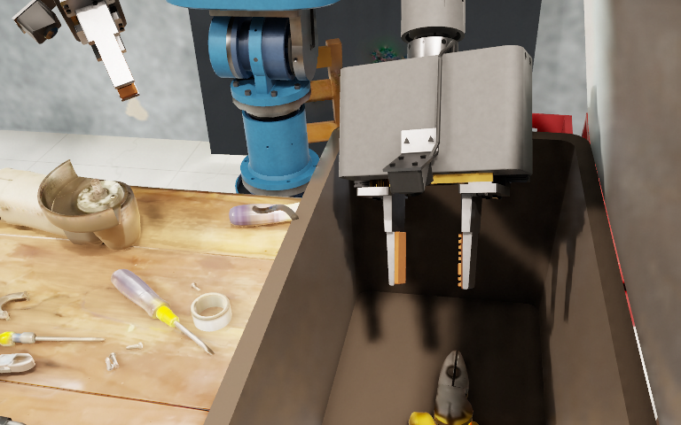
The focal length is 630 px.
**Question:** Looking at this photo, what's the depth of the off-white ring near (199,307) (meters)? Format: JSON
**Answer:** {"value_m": 0.660}

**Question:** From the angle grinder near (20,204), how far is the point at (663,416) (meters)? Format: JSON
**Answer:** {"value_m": 0.706}

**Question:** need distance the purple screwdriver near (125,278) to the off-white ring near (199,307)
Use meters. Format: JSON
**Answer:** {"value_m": 0.093}

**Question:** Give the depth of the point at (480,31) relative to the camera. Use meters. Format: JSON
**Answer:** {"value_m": 2.007}

